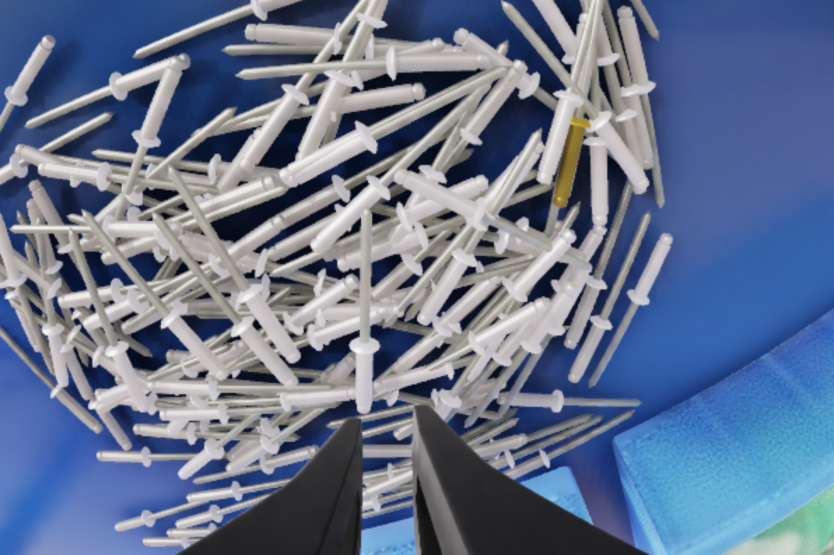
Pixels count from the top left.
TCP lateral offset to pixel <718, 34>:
7 centimetres right.
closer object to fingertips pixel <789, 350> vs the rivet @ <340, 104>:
The rivet @ <340, 104>.
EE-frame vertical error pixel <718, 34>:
8 centimetres up.
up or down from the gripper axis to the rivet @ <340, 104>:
Up.
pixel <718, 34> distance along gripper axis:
2 centimetres.
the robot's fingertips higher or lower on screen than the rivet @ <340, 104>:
Lower.
